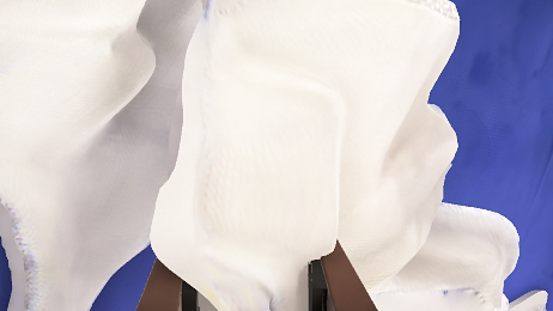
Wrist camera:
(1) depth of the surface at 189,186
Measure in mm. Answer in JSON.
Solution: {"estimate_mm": 170}
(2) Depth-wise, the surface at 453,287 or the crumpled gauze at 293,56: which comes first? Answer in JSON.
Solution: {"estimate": "crumpled gauze at 293,56"}
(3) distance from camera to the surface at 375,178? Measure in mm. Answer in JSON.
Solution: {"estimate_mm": 209}
